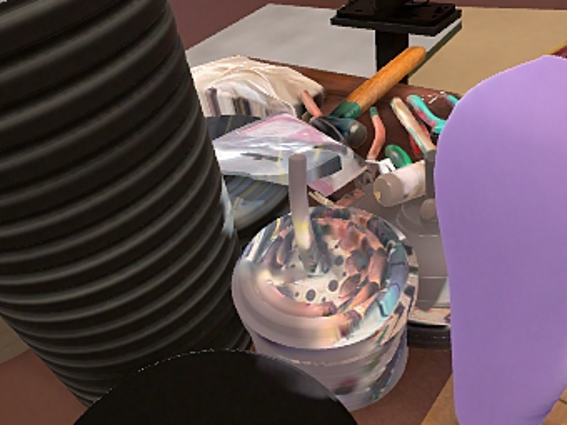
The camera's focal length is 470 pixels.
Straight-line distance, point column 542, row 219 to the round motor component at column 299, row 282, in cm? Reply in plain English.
17.6 centimeters or so.

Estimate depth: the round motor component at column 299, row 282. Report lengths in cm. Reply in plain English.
Roughly 32.3 centimeters.

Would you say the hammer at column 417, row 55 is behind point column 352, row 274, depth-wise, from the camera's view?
yep

